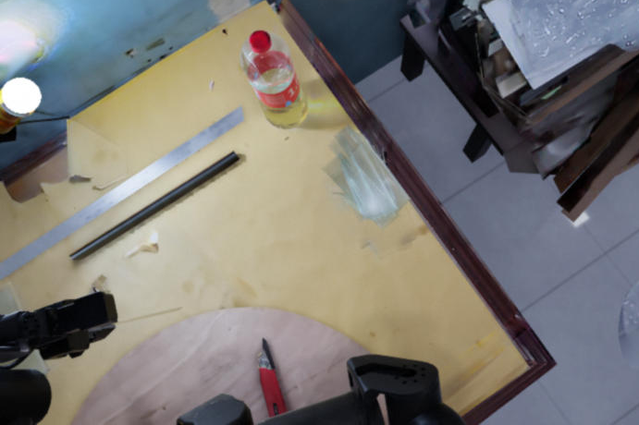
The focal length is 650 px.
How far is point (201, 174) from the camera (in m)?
1.22
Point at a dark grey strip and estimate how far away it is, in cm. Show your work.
Location: (187, 188)
Edge pixels: (72, 259), (236, 155)
Size in the image = √((236 − 72)² + (259 − 155)²) = 194 px
True size ≈ 35.5 cm
Distance = focal length × true size / size in the image = 650 × 35.5 / 194 = 118.9 cm
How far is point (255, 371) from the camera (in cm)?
116.1
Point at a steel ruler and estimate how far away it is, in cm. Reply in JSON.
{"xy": [79, 219], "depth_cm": 122.4}
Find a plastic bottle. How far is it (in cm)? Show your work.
Location: (276, 103)
Edge pixels: (253, 88), (296, 74)
Size in the image = √((296 − 253)² + (88 − 74)²) = 45 px
True size ≈ 7.7 cm
Distance = focal length × true size / size in the image = 650 × 7.7 / 45 = 111.2 cm
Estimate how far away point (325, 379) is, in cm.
115.8
